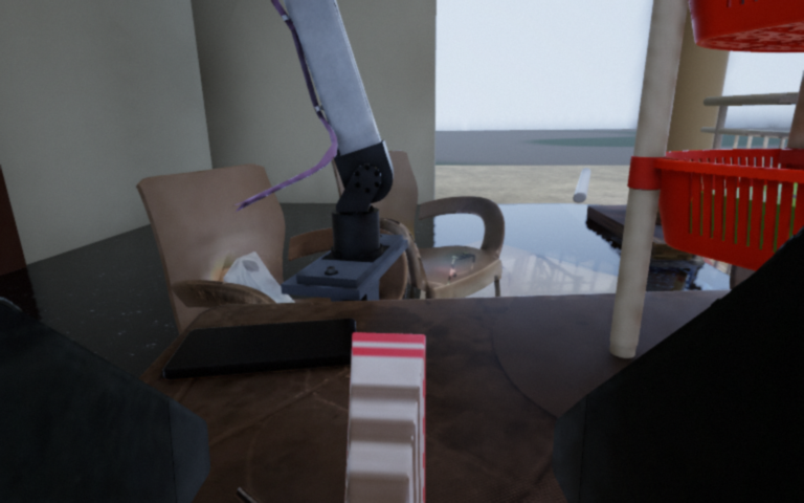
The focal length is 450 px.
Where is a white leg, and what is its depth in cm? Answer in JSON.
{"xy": [627, 343], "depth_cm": 36.0}
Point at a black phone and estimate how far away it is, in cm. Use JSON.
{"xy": [206, 357], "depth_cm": 35.8}
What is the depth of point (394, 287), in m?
1.183
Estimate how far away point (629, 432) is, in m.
0.066
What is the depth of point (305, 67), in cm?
53.1
